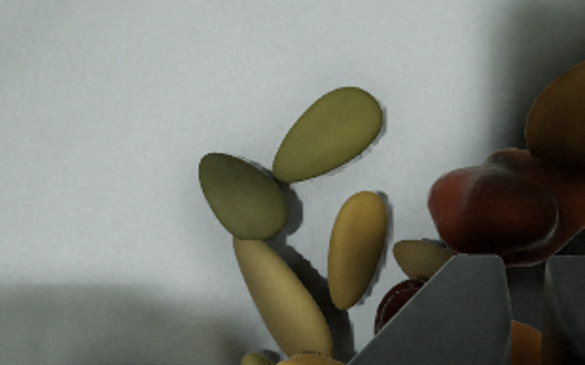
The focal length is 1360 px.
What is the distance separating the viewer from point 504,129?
129 millimetres

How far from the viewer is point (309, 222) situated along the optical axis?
13.0cm

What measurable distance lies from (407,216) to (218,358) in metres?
0.022

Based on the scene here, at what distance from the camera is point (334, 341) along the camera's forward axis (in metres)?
0.130

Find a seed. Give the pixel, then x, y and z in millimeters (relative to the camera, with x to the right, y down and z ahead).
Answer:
(281,305), at (-1, 11, 124)

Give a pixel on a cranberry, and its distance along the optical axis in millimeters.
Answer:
[483, 218], 117 millimeters

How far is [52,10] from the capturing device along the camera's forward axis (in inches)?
4.89

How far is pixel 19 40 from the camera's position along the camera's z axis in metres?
0.124

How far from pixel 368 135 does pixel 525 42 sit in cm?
1.8

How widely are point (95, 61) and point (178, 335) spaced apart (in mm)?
27

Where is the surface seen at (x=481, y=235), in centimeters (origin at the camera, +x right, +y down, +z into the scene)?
(1.6, 0.5, 11.7)

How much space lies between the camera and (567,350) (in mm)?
93

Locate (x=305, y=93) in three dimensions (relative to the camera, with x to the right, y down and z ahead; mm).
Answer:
(1, -9, 130)

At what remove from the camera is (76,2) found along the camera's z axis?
0.125m

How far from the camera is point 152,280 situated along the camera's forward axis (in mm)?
130
